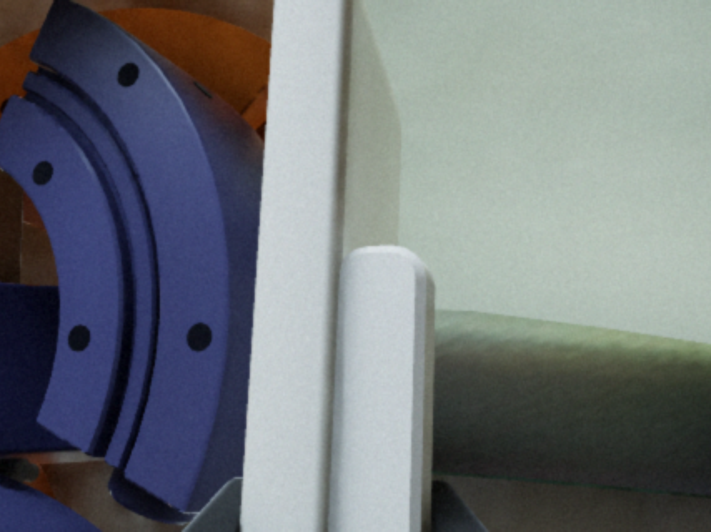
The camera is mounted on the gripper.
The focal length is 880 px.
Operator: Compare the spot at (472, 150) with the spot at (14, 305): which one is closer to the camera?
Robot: spot at (14, 305)
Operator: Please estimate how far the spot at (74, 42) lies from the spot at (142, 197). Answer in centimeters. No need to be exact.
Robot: 3
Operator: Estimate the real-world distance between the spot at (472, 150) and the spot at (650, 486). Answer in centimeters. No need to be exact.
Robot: 18
